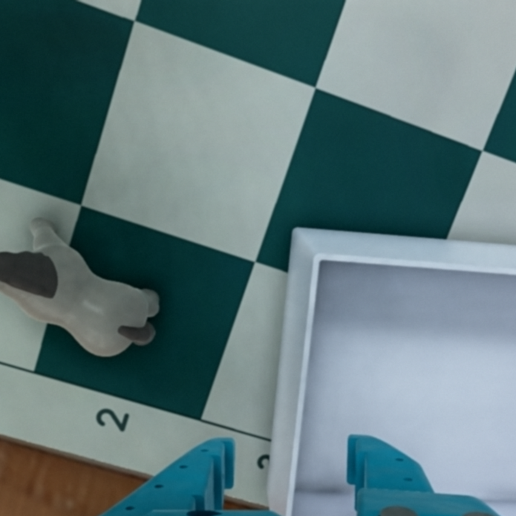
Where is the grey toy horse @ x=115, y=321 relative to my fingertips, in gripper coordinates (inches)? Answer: 1.9 in left, 1.1 in up and 0.6 in forward
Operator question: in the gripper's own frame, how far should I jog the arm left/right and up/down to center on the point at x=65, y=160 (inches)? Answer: 2.7 in left and 2.7 in up
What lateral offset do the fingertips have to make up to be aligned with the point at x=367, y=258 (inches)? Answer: 0.7 in right
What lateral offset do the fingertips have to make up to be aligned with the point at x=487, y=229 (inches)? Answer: 2.5 in right
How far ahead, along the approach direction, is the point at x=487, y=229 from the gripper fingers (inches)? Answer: 2.5 in
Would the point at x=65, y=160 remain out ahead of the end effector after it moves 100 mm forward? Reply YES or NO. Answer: NO
